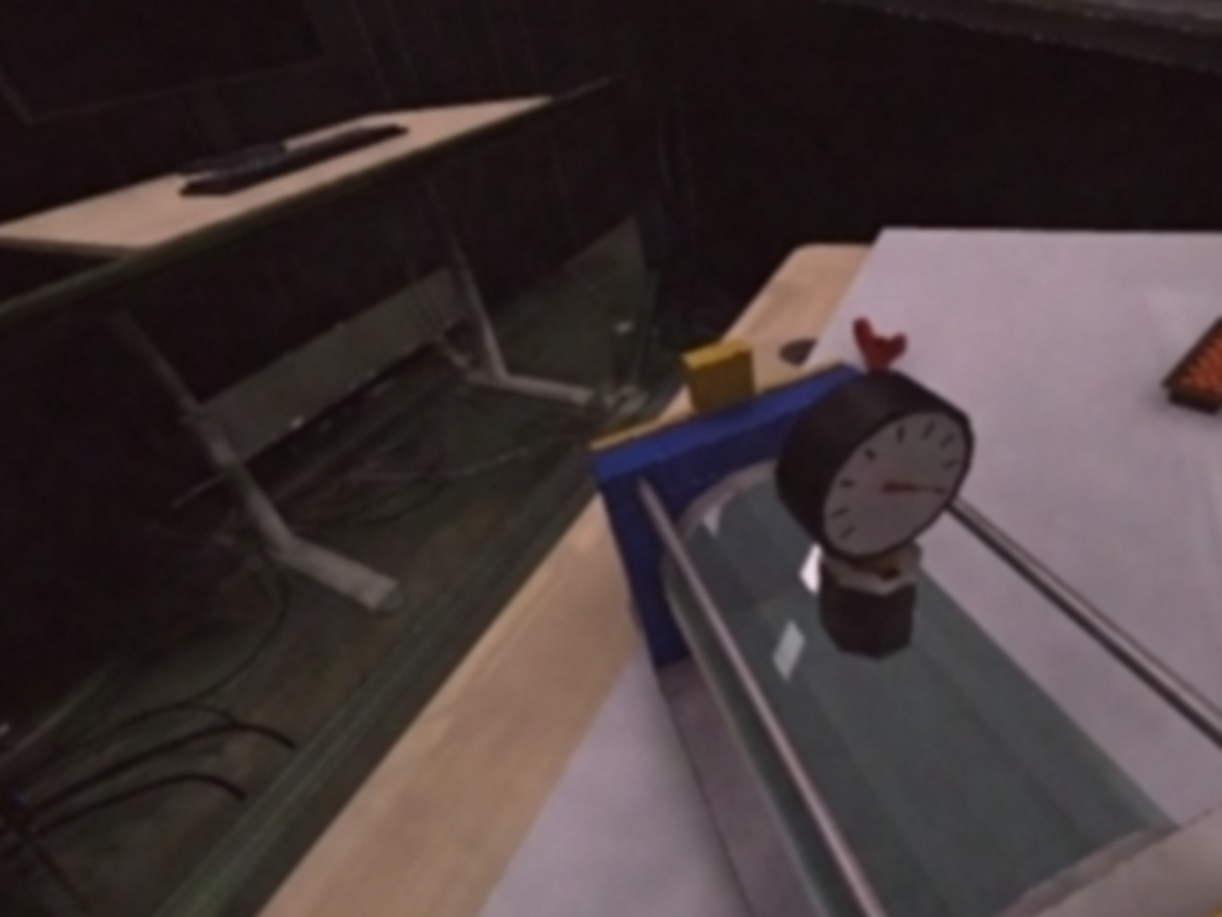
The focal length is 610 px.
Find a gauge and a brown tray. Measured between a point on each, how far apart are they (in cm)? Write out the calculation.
Gauge: pixel (881, 485), depth ≈ 13.6 cm
Brown tray: pixel (1211, 379), depth ≈ 38.7 cm
Gap across the image ≈ 30.1 cm
Depth gap = 38.7 - 13.6 = 25.1 cm
Total distance = √(gap across the image² + depth gap²) = √(30.1² + 25.1²) = 39.2 cm
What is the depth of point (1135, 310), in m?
0.492
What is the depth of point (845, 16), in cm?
142.2
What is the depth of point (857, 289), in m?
0.599
